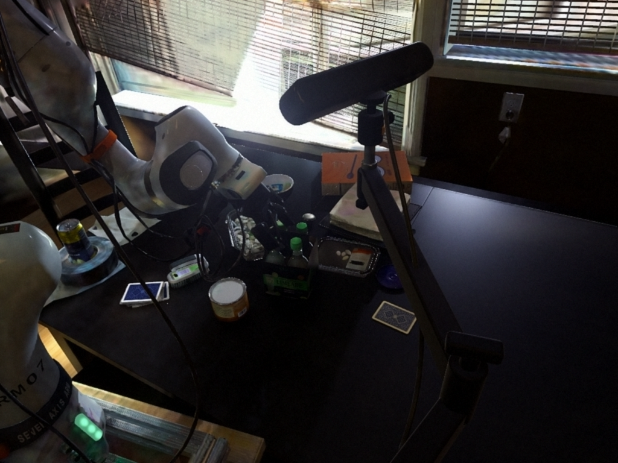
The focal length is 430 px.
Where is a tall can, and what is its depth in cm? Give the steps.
Position in the image: (74, 242)
Endpoints: (65, 220), (86, 261)
Span in pixels = √((86 - 65)² + (261 - 220)²) = 46 px
Physical span ≈ 11.8 cm
Depth = focal length · physical span / span in pixels = 430 · 11.8 / 46 = 110.3 cm
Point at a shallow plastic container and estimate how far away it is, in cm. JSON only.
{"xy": [358, 262], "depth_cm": 112.0}
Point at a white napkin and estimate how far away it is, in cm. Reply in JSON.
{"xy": [62, 291], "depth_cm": 109.4}
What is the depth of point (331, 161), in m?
1.452
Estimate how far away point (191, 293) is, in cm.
106.9
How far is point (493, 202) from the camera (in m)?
1.305
